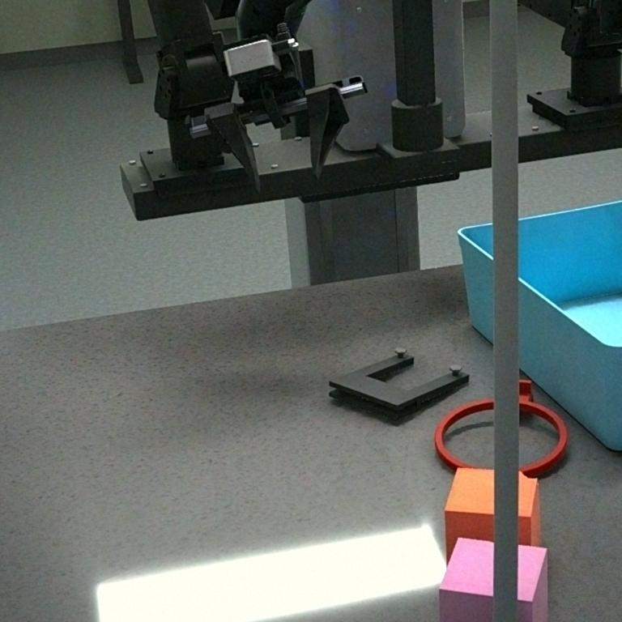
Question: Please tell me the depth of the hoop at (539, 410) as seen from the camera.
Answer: About 43.1 in.

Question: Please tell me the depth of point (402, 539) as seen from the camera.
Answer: About 37.8 in.

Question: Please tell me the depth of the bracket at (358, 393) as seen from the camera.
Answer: About 45.4 in.

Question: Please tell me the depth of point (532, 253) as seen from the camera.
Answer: About 51.7 in.

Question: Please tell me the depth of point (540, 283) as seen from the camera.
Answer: About 52.3 in.

